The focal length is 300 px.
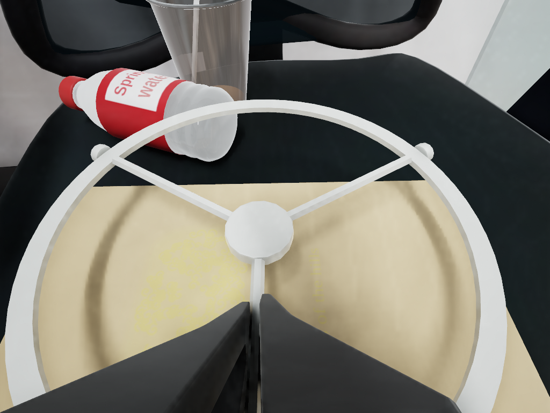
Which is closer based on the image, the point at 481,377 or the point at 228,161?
the point at 481,377

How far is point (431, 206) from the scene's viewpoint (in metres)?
0.172

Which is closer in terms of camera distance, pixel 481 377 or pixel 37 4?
pixel 481 377

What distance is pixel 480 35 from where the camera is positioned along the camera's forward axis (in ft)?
2.228

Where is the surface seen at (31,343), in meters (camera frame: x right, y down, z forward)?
(-0.078, 0.044, 0.096)

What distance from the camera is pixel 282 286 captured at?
0.472 ft

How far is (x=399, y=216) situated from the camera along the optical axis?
168mm

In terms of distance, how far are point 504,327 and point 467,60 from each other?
2.713ft

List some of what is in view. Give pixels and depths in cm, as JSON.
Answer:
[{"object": "turntable roller ring", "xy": [247, 226], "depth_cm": 12.1}]

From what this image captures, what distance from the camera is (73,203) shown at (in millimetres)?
132

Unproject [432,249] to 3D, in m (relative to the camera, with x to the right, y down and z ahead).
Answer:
(0.081, 0.022, 0.155)

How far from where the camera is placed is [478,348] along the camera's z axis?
95 millimetres

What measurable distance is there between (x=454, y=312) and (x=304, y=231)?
0.078 m

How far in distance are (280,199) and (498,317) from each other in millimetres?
112

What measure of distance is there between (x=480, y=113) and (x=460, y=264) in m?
0.247

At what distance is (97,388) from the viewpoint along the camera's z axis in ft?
0.123

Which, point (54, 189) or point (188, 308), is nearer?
point (188, 308)

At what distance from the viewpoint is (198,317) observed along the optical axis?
0.135 metres
